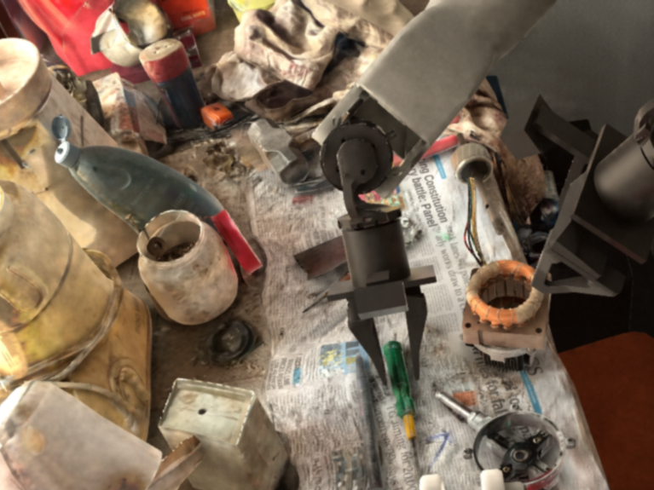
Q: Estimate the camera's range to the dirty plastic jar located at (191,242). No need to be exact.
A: 41 in
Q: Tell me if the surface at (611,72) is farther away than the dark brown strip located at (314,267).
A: yes
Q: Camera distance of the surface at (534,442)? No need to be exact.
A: 33 in
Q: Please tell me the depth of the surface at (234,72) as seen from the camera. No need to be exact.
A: 49 in
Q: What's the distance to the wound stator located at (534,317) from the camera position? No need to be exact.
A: 33 in
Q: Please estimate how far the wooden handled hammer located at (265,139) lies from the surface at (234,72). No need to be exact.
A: 6 in
